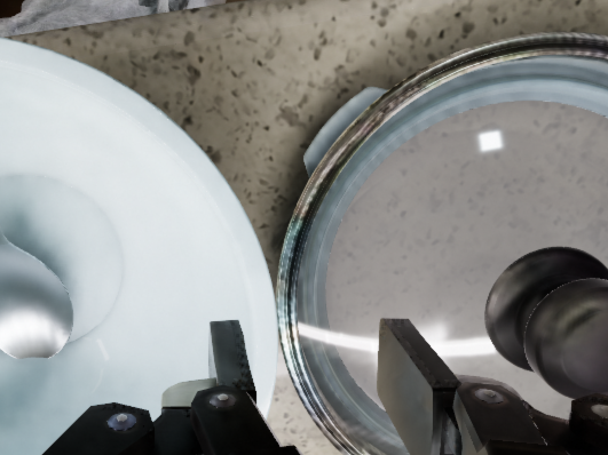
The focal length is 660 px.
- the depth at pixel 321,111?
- 263 mm
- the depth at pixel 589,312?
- 225 mm
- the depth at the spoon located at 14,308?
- 258 mm
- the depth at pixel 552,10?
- 268 mm
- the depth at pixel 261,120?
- 260 mm
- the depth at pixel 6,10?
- 996 mm
